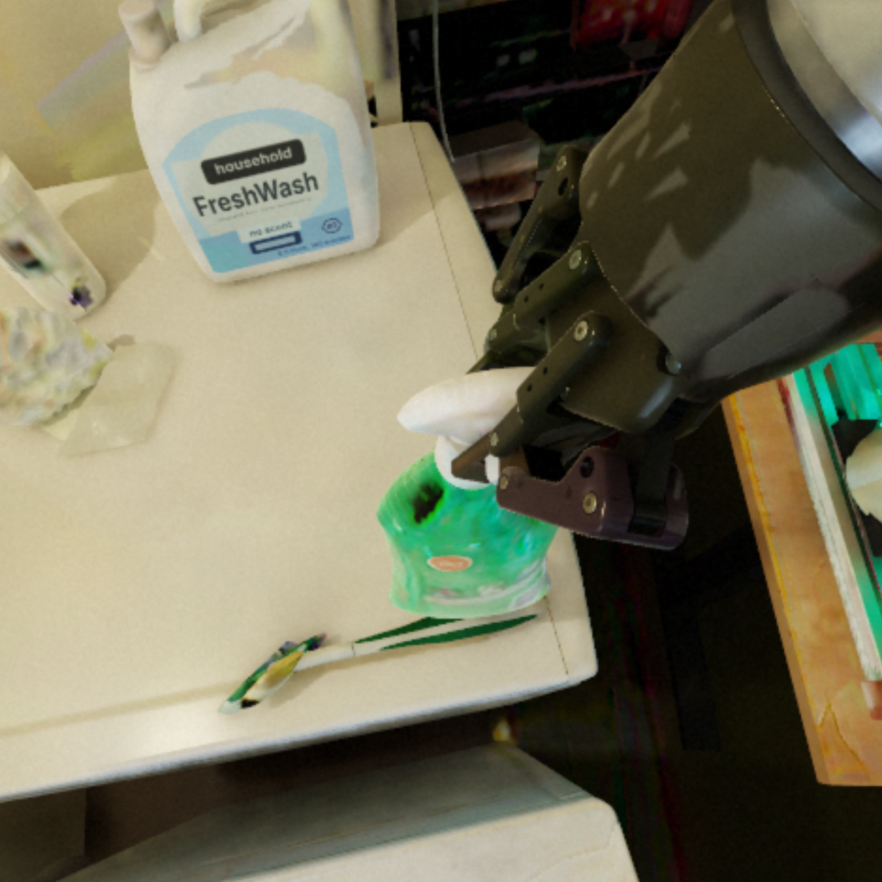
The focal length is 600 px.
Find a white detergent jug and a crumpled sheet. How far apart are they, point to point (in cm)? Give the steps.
White detergent jug: at (220, 147), depth ≈ 52.8 cm
Crumpled sheet: at (98, 405), depth ≈ 60.2 cm
Difference in the image plane ≈ 26.5 cm
Depth difference = 60.2 - 52.8 = 7.4 cm
Straight-line distance = sqrt(difference in the image plane^2 + depth difference^2) = sqrt(26.5^2 + 7.4^2) = 27.5 cm
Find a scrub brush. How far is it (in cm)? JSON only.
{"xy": [264, 685], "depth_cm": 45.3}
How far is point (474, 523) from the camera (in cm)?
29.9
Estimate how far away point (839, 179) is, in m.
0.095
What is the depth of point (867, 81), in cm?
8.3
